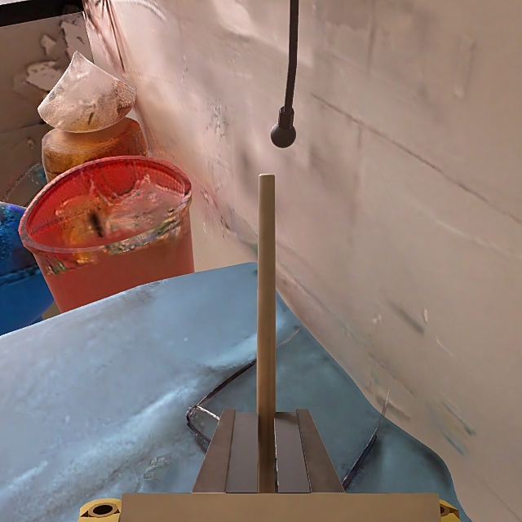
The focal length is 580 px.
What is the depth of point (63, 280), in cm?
86.4
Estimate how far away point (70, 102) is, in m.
1.09
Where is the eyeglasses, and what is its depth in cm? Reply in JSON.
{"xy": [196, 421], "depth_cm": 47.9}
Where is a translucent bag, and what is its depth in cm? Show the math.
Pixel: (75, 105)
Endpoints: (69, 131), (108, 73)
Size in the image = √((108 − 69)² + (131 − 73)²) = 70 px
True size ≈ 13.8 cm
Depth = focal length × true size ÷ size in the image = 580 × 13.8 ÷ 70 = 114.3 cm
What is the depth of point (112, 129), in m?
1.18
